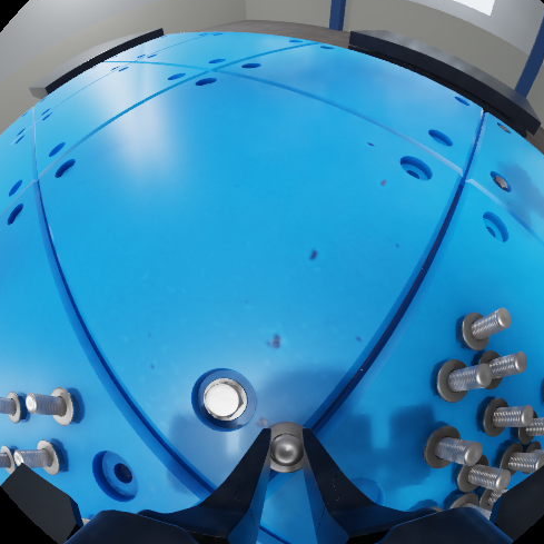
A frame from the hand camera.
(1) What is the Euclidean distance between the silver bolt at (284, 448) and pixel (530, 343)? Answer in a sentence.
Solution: I get 25.8 centimetres.
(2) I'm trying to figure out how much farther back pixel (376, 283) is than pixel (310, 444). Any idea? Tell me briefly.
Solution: About 9.6 centimetres.
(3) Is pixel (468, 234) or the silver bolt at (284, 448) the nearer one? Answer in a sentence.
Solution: The closer one is the silver bolt at (284, 448).
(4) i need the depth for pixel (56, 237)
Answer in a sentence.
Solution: It's 22.6 centimetres away.
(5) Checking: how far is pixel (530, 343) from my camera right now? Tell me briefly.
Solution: Maybe 14.8 centimetres.
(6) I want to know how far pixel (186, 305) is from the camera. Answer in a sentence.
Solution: The depth is 18.6 centimetres.
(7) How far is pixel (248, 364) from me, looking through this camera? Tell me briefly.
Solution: Estimated at 16.5 centimetres.
